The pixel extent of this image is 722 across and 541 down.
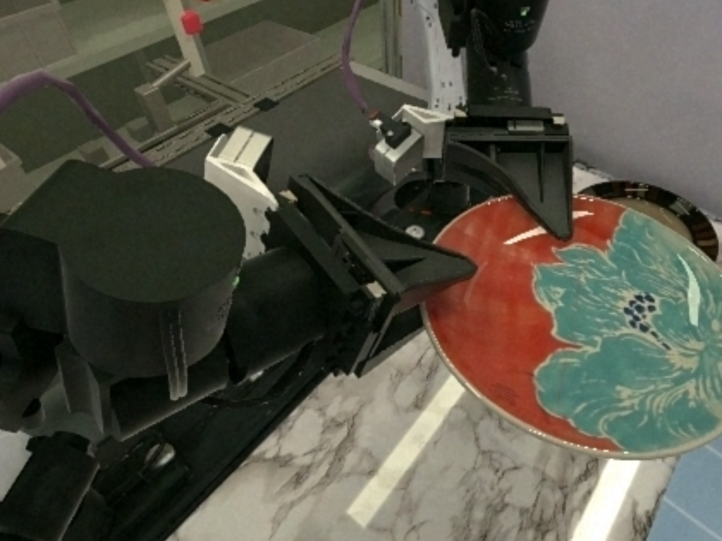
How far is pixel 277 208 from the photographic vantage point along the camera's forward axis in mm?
294

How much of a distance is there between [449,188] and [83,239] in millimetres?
632

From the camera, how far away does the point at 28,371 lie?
0.23 meters

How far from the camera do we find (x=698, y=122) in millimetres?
724

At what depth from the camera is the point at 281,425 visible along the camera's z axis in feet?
2.05

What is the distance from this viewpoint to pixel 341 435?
608 mm

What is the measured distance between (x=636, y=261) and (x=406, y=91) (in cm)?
83.5

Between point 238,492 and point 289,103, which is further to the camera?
point 289,103

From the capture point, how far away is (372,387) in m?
0.64

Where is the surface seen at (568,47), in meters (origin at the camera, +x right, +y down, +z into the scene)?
(0.351, -0.380, 0.805)

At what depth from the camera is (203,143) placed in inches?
41.02

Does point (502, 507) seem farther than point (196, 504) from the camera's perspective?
No

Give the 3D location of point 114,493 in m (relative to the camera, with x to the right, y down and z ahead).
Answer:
(-0.240, 0.219, 0.565)

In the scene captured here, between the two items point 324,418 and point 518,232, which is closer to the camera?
point 518,232

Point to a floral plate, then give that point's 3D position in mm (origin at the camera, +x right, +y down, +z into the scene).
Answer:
(631, 299), at (190, 21, 341)

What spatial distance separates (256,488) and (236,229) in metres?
0.47

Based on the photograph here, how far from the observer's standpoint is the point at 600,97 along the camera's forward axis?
813mm

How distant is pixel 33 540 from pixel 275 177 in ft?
2.02
